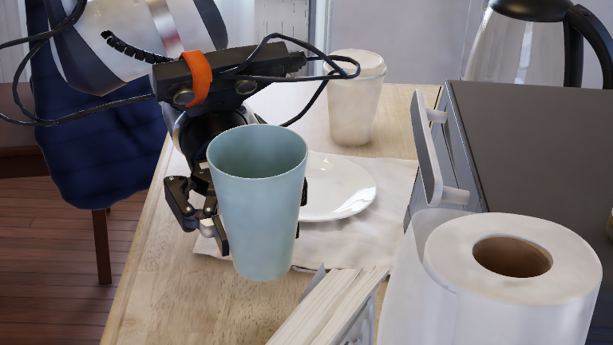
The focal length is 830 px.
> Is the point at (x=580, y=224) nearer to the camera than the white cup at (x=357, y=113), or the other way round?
Closer: the point at (x=580, y=224)
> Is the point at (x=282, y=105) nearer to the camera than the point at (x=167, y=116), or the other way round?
Closer: the point at (x=167, y=116)
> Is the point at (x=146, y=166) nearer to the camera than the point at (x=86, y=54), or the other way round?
Closer: the point at (x=86, y=54)
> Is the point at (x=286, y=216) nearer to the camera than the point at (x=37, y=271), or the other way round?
Closer: the point at (x=286, y=216)
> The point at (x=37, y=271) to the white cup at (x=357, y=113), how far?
Around 155.1 cm.
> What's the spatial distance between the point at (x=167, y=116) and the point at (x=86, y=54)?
Roughly 10.9 cm in a straight line.
